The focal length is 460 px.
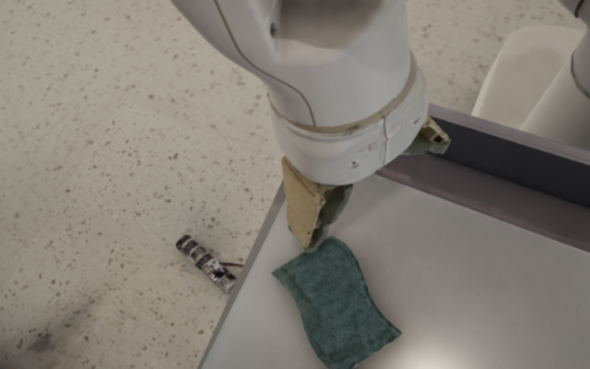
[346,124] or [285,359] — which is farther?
[285,359]

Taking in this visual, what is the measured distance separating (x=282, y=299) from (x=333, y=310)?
60mm

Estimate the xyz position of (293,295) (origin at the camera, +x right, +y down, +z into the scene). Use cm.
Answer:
(-0.1, 9.9, 40.8)

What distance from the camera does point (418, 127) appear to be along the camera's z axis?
0.895 ft

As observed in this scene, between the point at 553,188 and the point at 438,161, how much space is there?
163mm

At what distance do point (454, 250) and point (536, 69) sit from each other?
2.848ft

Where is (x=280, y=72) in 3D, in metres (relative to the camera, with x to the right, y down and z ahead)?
(-0.006, -0.050, 0.204)

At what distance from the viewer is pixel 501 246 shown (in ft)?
1.384

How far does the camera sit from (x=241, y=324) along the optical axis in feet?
1.432

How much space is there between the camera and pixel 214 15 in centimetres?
18.2

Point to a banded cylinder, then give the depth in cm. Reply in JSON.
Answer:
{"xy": [193, 252], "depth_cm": 134.7}

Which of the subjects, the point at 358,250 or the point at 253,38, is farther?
the point at 358,250

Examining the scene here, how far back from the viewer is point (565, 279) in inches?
15.87

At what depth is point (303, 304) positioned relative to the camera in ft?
1.325

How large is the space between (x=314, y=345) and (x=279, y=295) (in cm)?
6.6

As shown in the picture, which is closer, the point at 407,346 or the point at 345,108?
the point at 345,108

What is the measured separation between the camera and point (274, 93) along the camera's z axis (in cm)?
23.1

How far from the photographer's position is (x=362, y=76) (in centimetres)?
20.5
